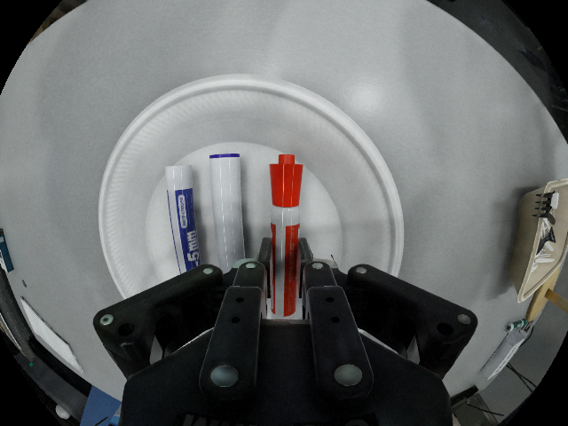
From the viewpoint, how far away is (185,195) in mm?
123

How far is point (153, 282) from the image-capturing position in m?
0.149

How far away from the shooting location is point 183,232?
0.126 meters

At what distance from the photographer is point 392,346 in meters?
0.066

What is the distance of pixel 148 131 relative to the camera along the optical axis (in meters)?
0.106

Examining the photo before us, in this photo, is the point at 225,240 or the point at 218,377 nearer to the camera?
the point at 218,377

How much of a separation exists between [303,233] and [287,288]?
4.0cm

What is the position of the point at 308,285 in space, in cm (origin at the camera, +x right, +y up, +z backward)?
(0.9, -2.7, -7.6)

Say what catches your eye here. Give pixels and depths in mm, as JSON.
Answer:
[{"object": "large white marker", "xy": [224, 162], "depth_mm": 115}]

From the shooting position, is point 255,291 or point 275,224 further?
point 275,224

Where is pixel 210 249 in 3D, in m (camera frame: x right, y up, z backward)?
(-0.054, -0.027, -0.148)

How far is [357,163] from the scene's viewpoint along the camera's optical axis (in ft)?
0.367

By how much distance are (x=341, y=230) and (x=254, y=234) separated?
6.1 centimetres

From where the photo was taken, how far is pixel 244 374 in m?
0.034

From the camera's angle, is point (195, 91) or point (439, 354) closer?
point (439, 354)

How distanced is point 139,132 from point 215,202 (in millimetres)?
68

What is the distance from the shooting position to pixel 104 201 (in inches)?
4.50

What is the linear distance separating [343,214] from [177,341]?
0.121m
